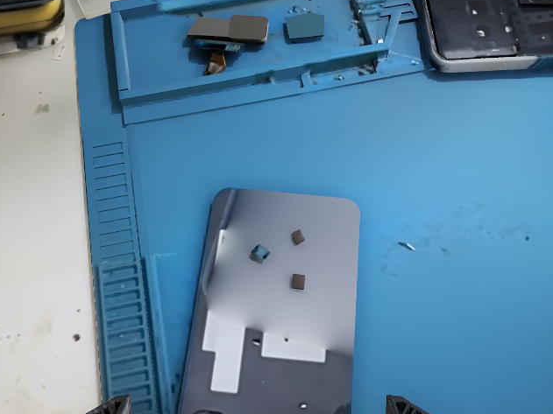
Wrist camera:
### In terms of distance from the camera, does the grey phone back cover at (x=285, y=358) exceed the small teal block at (x=308, y=30)?
No

### Range to the surface at (x=426, y=396)? I need it in cm.
21.6 cm

### which is deeper the small stepped block at (x=223, y=28) or the surface at (x=418, y=324)
The small stepped block at (x=223, y=28)

